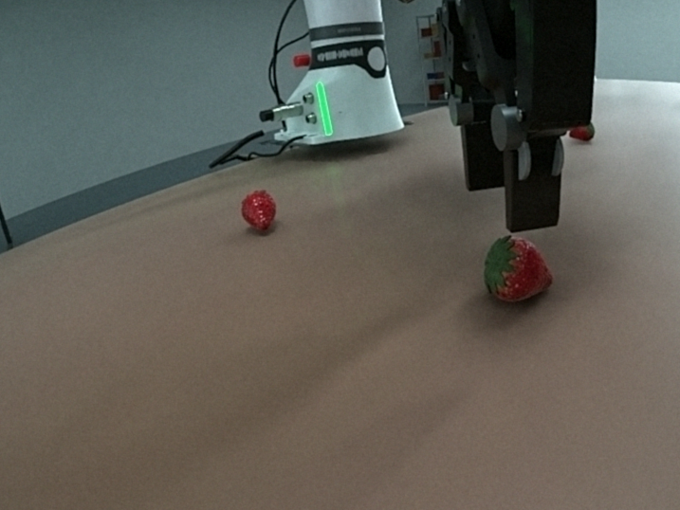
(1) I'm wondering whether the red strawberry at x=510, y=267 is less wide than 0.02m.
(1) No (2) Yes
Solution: 1
